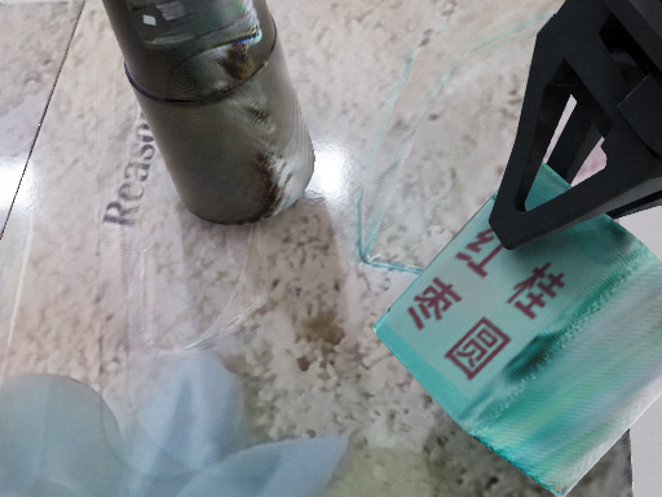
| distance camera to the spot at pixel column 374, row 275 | 0.537 meters |
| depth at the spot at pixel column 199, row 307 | 0.543 meters |
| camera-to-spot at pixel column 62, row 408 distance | 0.522 meters |
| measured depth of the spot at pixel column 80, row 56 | 0.671 meters |
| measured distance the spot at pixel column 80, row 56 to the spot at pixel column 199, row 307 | 0.217 meters |
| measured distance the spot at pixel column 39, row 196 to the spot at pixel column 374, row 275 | 0.204 meters |
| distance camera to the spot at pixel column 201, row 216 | 0.575 meters |
